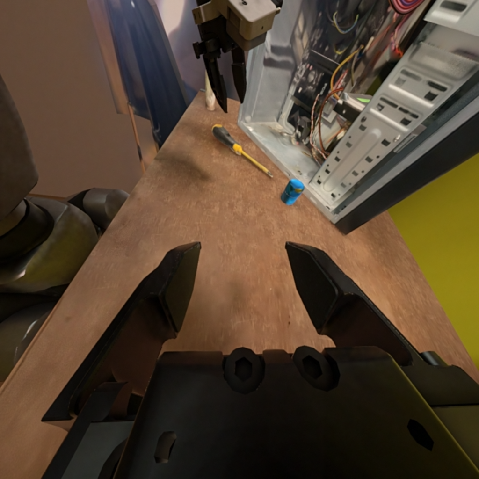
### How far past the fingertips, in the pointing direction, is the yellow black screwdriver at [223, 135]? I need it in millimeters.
343 millimeters.

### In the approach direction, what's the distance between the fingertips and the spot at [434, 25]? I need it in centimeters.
17.0 centimeters.

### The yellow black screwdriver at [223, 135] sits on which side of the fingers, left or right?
Left.

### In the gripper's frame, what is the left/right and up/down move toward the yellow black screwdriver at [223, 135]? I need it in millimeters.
32 millimeters to the left, 89 millimeters up.

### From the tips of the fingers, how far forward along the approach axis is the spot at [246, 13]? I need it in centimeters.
19.1 centimeters.

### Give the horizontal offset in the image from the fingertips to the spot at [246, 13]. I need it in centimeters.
1.0 centimeters to the right.

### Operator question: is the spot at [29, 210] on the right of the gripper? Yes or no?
No.

